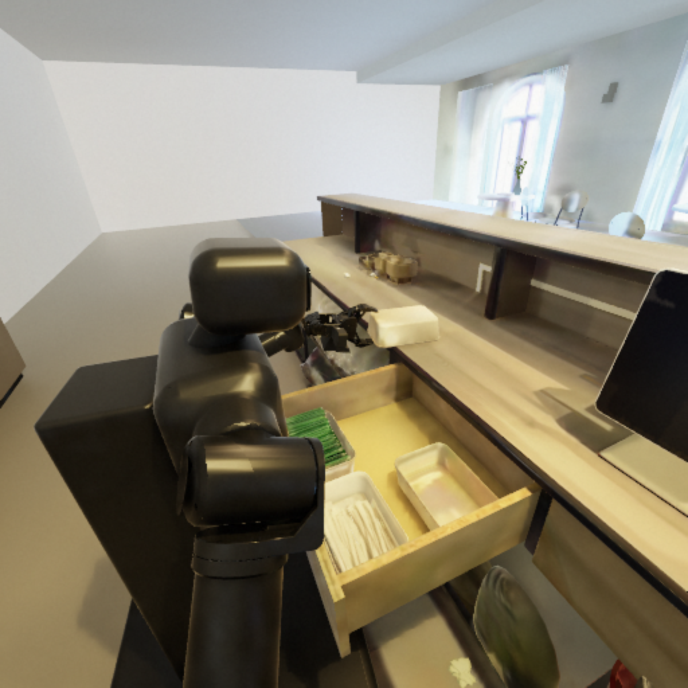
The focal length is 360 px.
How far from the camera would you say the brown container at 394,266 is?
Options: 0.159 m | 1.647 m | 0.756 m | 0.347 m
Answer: 1.647 m
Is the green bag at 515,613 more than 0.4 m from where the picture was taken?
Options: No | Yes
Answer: Yes
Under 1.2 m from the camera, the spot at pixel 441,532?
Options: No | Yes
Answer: Yes
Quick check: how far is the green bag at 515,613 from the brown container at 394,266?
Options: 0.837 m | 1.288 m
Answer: 1.288 m
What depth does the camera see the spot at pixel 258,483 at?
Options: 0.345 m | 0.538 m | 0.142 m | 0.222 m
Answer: 0.345 m
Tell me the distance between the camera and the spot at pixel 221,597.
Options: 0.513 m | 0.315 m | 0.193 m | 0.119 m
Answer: 0.315 m
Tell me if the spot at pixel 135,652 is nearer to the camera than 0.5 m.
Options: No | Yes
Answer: No
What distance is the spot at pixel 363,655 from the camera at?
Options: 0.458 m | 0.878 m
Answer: 0.878 m
